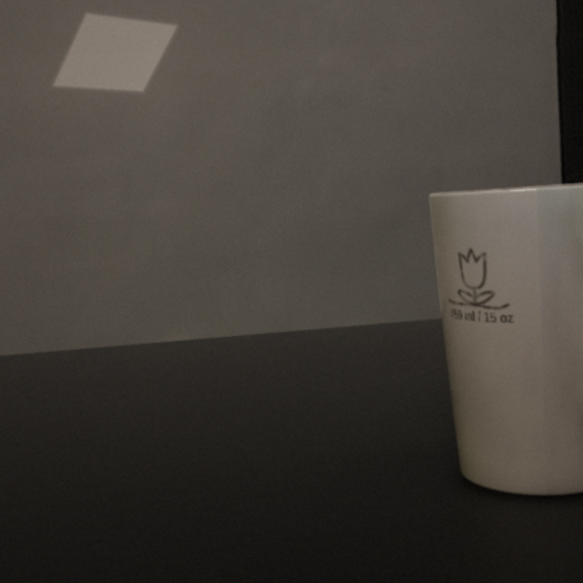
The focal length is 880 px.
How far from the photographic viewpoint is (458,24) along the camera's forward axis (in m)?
1.324

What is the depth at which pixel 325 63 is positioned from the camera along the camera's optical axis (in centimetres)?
130.0

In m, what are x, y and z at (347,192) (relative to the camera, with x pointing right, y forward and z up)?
(0.083, 1.321, 0.149)

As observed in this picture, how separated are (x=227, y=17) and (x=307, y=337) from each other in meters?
0.623

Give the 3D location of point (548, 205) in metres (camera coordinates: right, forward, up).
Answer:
(0.101, 0.346, 0.034)

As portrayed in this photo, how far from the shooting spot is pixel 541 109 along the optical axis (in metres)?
1.354

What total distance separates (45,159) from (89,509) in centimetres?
95.0

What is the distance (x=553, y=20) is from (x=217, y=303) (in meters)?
0.672

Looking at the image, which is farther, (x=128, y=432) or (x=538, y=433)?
(x=128, y=432)

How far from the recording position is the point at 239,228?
4.272 feet

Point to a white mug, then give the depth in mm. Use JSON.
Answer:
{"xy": [563, 358], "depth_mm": 355}

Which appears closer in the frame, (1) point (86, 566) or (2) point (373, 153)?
(1) point (86, 566)

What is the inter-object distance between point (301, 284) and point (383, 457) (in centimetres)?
89.1

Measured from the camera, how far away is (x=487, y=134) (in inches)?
52.96

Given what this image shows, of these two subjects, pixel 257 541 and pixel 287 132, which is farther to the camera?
pixel 287 132

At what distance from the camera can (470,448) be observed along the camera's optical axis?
0.384 metres

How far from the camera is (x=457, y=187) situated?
4.414 feet

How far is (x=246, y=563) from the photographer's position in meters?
0.317
